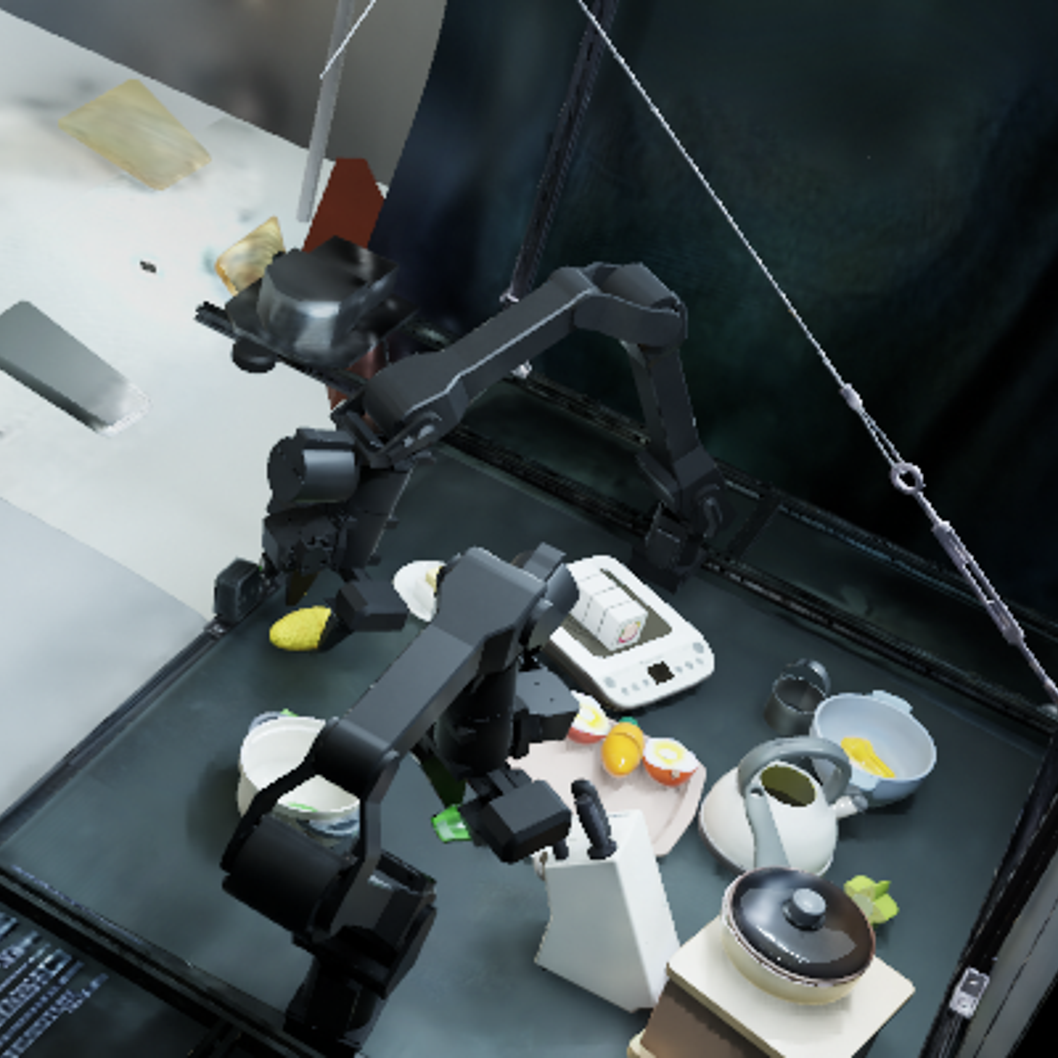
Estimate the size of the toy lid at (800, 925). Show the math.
Real span: about 11.9 cm
Edges: (730, 890), (872, 962)
Span in the image = sqrt((872 - 730)^2 + (962 - 890)^2) = 159 px
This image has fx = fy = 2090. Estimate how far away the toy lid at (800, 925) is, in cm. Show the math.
Depth = focal length * real span / span in the image = 2090 * 11.9 / 159 = 156.4 cm
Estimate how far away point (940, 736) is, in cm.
209.2
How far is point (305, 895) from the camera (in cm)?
128.2
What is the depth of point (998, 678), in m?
2.197
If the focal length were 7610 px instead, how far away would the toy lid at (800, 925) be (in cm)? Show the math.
Depth = focal length * real span / span in the image = 7610 * 11.9 / 159 = 569.6 cm
